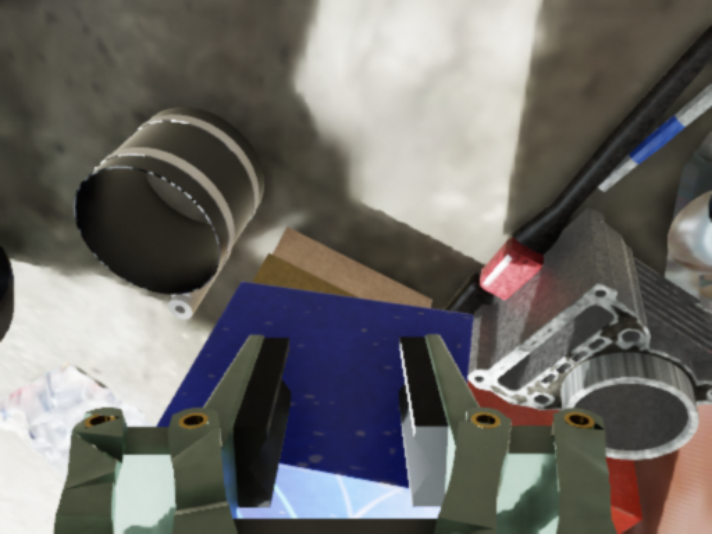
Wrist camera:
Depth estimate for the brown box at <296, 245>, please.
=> 42.8 cm.
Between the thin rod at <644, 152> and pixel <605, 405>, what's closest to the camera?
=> The thin rod at <644, 152>.
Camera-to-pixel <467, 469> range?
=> 11.3 cm.
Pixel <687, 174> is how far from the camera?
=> 34.7 cm.
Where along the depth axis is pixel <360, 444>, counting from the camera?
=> 17.5 cm.
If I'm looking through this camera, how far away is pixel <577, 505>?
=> 10.6 cm.
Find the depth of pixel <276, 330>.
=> 21.2 cm.
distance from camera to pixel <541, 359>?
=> 37.7 cm.
